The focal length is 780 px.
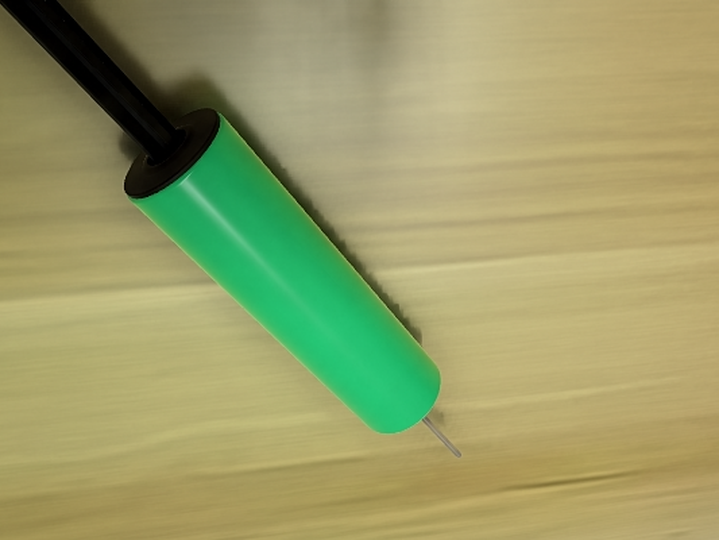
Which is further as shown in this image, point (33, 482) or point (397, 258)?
point (33, 482)

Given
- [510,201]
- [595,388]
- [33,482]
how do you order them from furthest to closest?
[595,388] → [33,482] → [510,201]

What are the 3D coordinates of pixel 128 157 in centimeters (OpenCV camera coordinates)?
(-6.0, -2.9, 20.2)

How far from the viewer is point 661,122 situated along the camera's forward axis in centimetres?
22.8

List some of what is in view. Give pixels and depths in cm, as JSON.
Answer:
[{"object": "green hand pump", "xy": [223, 192], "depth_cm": 18.0}]

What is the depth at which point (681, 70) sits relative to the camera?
0.220 m

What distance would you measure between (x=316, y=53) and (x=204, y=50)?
2.8 centimetres

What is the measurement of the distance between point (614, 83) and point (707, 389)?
0.464 feet

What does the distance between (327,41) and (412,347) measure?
0.091 m

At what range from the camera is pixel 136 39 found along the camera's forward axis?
0.611ft

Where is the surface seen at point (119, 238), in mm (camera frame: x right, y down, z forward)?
(-66, -9, 215)

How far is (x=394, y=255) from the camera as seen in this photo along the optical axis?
9.31 inches

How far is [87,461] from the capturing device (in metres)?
0.260

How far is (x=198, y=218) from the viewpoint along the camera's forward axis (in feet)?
0.595

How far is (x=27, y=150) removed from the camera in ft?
0.643

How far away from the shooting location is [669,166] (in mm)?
237

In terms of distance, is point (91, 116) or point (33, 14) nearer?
point (33, 14)

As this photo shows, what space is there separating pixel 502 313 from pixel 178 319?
0.104m
